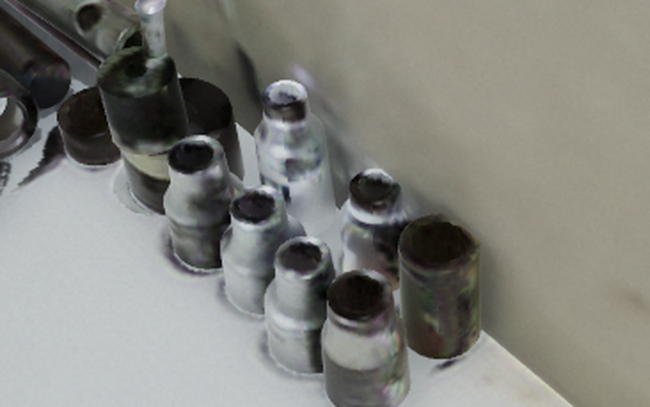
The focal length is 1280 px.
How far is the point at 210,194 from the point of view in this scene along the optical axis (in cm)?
36.7

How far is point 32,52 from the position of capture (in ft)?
1.402

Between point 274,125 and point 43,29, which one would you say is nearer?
point 274,125

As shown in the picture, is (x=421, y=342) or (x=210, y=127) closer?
(x=421, y=342)

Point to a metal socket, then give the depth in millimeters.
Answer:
[364,343], 324 millimeters

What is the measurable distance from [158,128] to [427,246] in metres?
0.085

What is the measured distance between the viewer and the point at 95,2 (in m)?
0.423

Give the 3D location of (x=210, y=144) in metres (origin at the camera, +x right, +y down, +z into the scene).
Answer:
(-0.033, -0.017, 0.368)

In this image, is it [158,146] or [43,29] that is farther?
[43,29]

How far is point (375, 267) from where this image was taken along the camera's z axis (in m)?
0.363

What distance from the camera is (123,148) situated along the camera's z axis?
37.7 centimetres

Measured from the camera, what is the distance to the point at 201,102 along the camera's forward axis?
39.6 cm

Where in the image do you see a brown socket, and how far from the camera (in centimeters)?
[455,329], 34.5 centimeters

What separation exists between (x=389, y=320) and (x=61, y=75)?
0.166m

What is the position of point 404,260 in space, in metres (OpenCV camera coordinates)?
(0.021, 0.015, 0.333)

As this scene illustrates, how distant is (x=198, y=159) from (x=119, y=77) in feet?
0.105

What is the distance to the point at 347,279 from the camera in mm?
327

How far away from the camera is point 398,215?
0.357 metres

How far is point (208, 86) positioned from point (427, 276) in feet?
0.361
